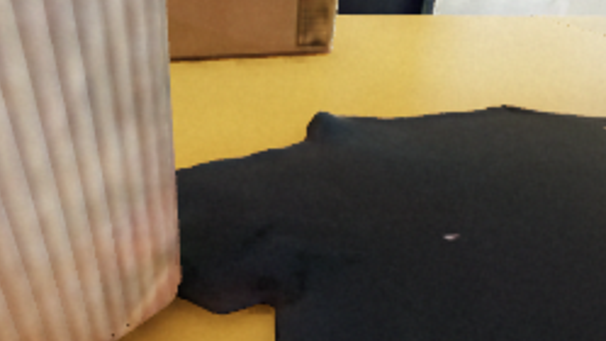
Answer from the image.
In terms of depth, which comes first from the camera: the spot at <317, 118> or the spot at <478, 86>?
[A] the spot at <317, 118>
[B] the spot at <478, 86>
A
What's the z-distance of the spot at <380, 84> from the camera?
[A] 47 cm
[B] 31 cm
A
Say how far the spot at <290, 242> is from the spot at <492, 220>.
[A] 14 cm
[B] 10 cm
B
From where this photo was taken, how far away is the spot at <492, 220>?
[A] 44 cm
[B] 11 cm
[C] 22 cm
C
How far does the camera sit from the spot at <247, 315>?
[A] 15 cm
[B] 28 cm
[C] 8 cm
A
